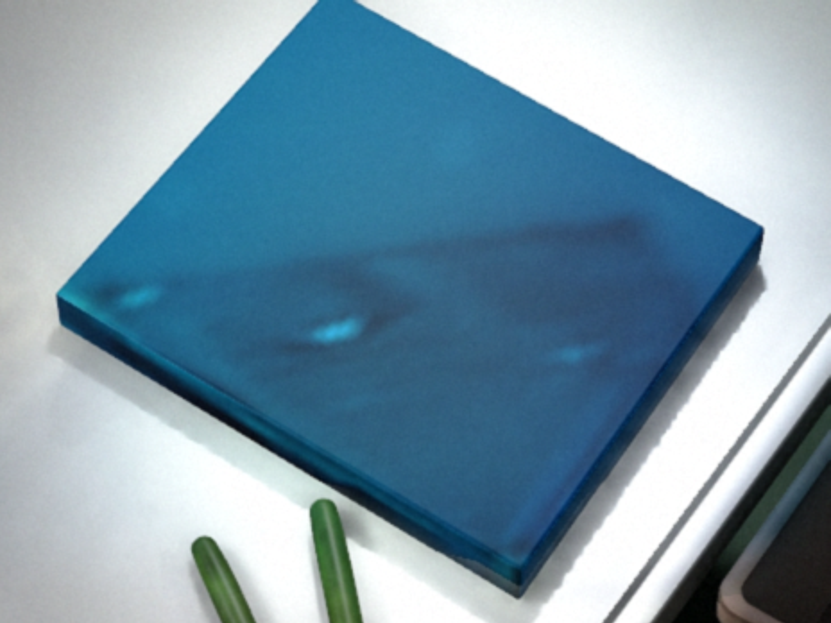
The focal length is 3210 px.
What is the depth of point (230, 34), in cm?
251.7
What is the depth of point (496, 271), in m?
2.345
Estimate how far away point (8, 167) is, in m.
2.445
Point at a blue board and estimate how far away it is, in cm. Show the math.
Position in the image: (391, 190)
Endpoints: (191, 142), (648, 419)
Span in pixels = sqrt((648 - 191)^2 + (419 - 142)^2) = 534 px
Real span: about 41.0 cm
Depth = focal length * real span / span in pixels = 3210 * 41.0 / 534 = 246.5 cm
